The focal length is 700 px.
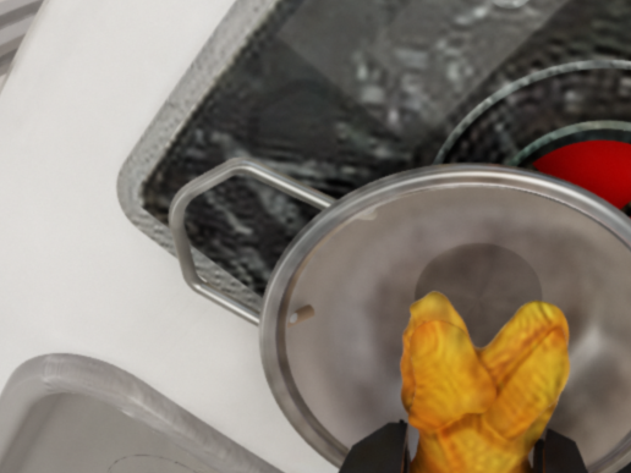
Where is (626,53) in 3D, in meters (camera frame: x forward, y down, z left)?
(0.141, -0.042, -0.066)

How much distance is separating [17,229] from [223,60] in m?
0.087

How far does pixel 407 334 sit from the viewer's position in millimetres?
131

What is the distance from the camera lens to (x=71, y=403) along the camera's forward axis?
31.0 centimetres

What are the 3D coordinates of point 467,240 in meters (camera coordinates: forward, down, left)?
(0.169, 0.001, -0.037)

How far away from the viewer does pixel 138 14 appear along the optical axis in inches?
6.46

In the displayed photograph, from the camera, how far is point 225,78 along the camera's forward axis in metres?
0.164

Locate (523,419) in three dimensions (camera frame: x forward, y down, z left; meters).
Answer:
(0.121, 0.033, -0.038)

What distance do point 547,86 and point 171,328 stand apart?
0.126 meters

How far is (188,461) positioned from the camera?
316mm

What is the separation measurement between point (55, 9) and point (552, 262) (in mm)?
141

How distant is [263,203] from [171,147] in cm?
2.7

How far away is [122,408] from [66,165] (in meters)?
0.080

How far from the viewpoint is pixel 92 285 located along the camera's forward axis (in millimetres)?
206

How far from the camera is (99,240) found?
197 millimetres

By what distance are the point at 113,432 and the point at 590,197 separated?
0.854ft

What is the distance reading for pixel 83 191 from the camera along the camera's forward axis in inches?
7.51

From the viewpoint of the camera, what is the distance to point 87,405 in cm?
31.1
